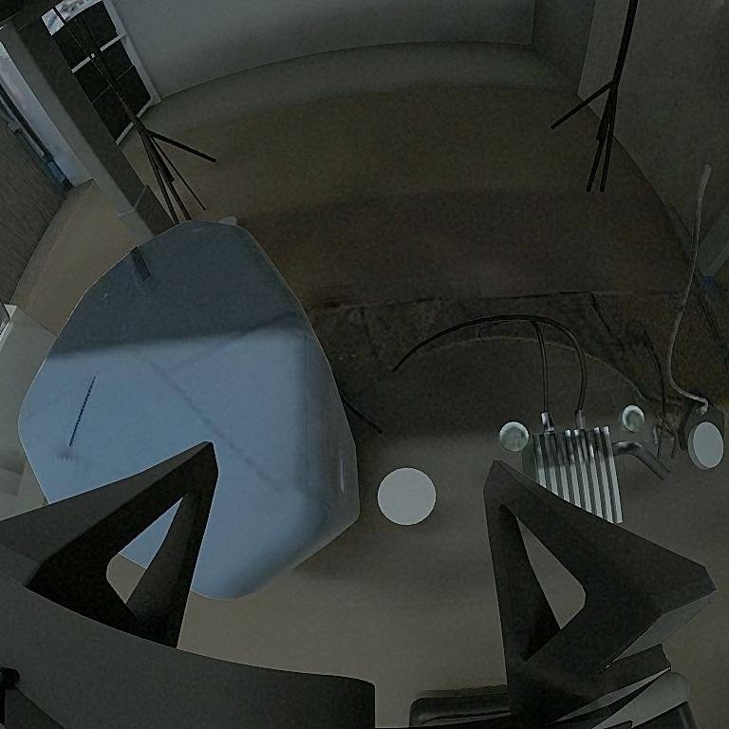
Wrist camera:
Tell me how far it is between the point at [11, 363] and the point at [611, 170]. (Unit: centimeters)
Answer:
roughly 190.0 cm
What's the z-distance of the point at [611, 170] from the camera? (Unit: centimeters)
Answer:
roughly 98.7 cm
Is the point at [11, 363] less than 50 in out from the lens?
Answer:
yes
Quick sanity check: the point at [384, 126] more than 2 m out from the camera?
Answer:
no
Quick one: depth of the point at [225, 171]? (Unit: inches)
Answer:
roughly 47.5 in
